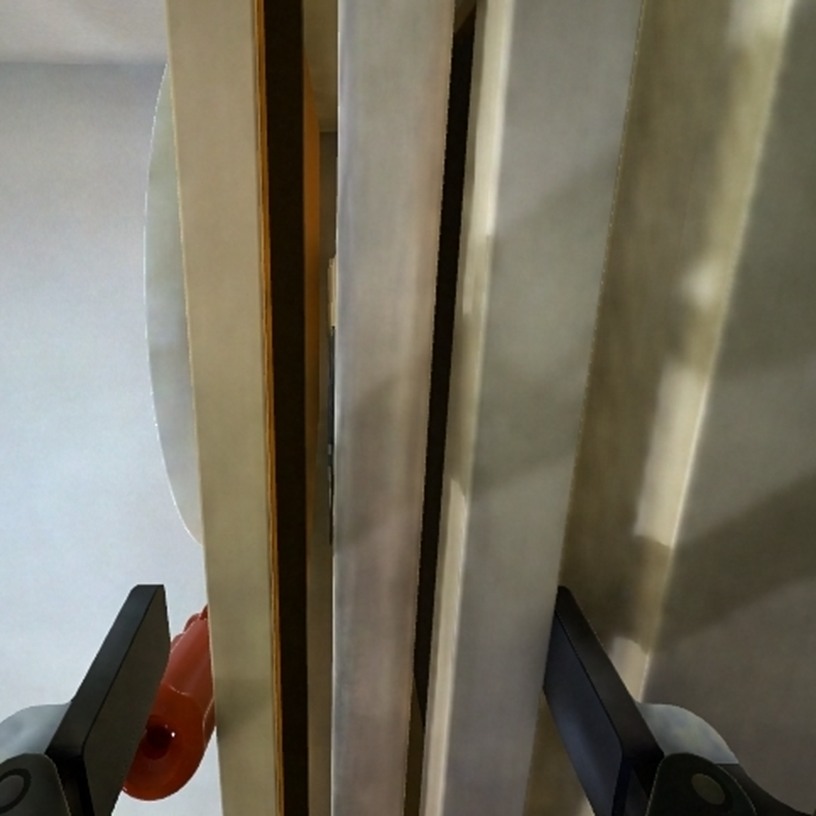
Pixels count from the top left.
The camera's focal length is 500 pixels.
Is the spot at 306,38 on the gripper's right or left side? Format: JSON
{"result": "left"}
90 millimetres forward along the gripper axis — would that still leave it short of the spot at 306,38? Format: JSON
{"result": true}
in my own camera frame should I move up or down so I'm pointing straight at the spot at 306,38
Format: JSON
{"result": "up"}
